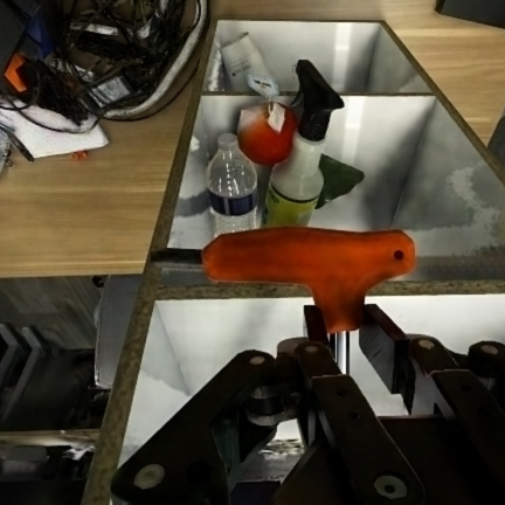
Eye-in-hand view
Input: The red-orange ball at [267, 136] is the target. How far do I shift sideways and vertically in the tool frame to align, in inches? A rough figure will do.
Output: left: 1 in, up: 4 in
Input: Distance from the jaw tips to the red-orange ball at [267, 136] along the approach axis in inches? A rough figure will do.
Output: about 11 in
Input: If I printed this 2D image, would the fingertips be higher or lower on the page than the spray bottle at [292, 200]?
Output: lower
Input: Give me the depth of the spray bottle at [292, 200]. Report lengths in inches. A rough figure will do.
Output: about 18 in
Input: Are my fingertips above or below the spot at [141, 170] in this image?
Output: below
